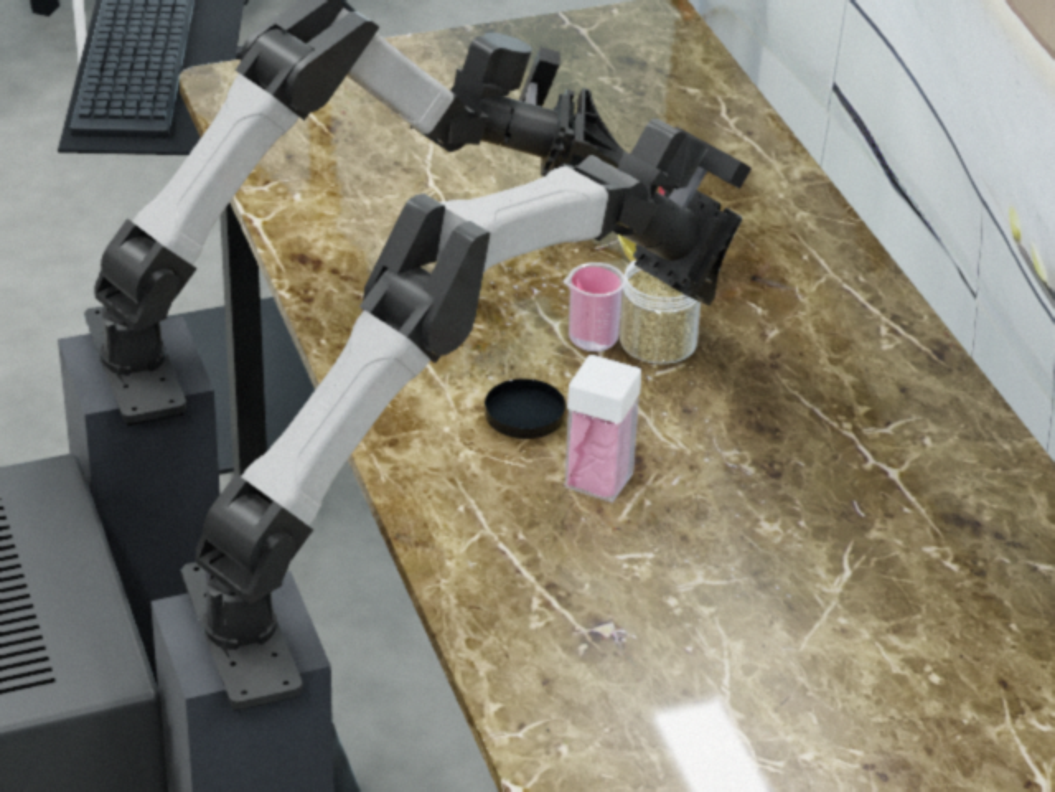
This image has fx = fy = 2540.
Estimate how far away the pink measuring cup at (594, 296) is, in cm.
276.8
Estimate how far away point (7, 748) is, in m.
2.451
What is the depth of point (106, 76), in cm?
331.3
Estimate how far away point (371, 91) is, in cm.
277.1
